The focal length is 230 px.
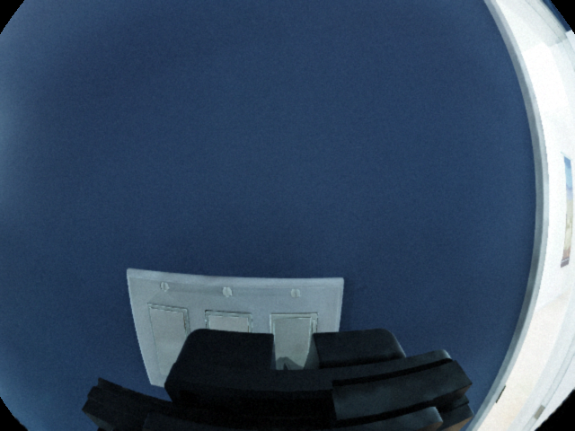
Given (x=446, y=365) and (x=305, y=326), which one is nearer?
(x=446, y=365)

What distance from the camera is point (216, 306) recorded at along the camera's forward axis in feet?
0.48

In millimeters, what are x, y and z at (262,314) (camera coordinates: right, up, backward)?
(-17, -68, -150)

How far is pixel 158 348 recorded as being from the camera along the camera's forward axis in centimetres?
14.2

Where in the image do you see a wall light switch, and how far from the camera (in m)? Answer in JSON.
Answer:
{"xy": [145, 294], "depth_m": 0.143}

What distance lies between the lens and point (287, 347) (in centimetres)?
15.1

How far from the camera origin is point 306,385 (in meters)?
0.03

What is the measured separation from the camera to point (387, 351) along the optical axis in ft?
0.13

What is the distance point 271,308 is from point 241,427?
4.91 inches

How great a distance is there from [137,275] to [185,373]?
143mm

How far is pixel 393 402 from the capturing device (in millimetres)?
29

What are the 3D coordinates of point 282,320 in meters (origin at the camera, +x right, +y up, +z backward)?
(-0.003, -0.072, -0.150)

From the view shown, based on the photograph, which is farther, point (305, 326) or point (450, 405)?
point (305, 326)

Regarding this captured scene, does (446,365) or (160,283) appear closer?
(446,365)

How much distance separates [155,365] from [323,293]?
0.499 ft

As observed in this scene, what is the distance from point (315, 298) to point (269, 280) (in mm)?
34

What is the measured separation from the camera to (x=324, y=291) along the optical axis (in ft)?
0.50

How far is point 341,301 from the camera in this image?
0.516ft
